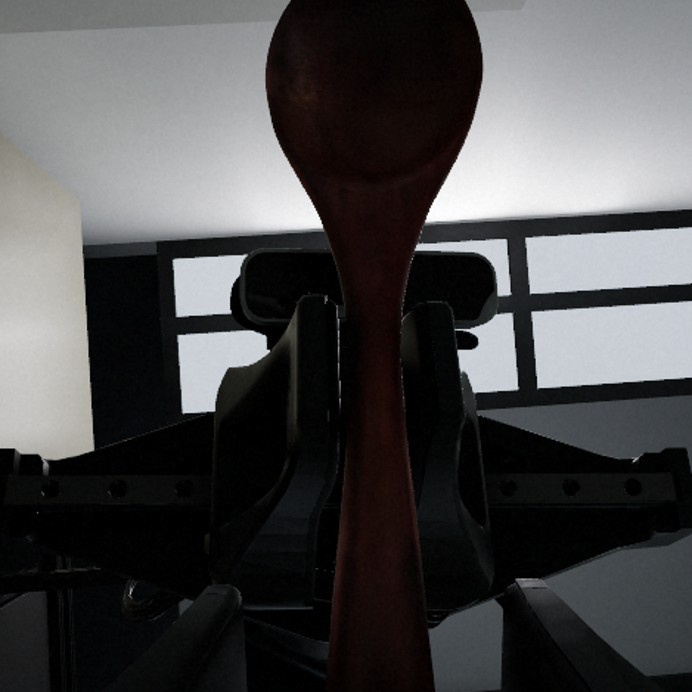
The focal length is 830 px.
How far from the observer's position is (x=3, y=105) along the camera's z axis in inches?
57.28

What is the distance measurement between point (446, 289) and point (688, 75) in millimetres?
1523

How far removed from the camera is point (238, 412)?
17.9 centimetres

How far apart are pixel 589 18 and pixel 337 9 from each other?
1.246 metres

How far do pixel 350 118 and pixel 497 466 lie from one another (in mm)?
95

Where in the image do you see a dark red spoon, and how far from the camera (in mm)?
(399, 64), 165 mm

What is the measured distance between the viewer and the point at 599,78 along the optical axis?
1.540 m

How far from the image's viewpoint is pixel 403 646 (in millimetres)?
106

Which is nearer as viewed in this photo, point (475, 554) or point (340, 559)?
point (340, 559)

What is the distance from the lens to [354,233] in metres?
0.140

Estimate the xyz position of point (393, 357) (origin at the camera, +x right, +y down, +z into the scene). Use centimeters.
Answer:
(0.7, 0.2, 12.6)

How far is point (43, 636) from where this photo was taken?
1.637 m

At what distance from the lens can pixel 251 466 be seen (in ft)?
0.599

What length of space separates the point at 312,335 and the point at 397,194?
0.114 ft

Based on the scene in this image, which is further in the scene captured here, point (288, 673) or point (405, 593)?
point (288, 673)

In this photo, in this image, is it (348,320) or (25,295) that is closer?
(348,320)

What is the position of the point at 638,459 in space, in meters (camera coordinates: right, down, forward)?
(0.071, 0.028, 0.203)

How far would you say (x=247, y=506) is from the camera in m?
0.179
